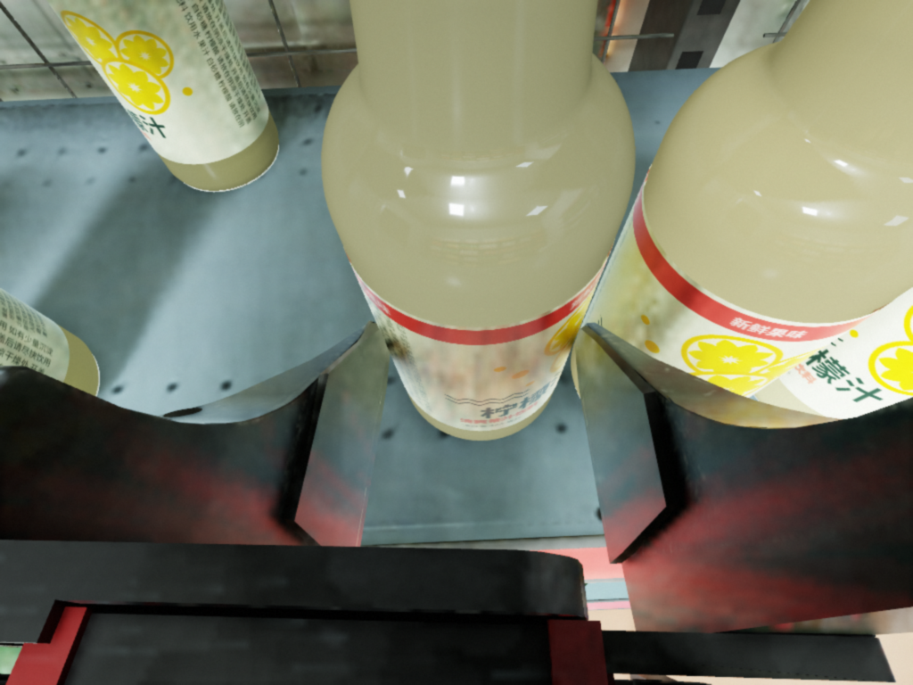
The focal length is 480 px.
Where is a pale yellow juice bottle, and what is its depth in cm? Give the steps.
Pixel: (191, 48)
Edge pixels: (124, 109), (235, 29)
Span in the image = √((235 − 124)² + (109 − 29)²) = 137 px
Actual span ≈ 6.4 cm
Distance from the camera = focal length × actual span / span in the image = 480 × 6.4 / 137 = 22.4 cm
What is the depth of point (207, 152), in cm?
24.5
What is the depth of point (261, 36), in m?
0.36
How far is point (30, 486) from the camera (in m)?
0.04
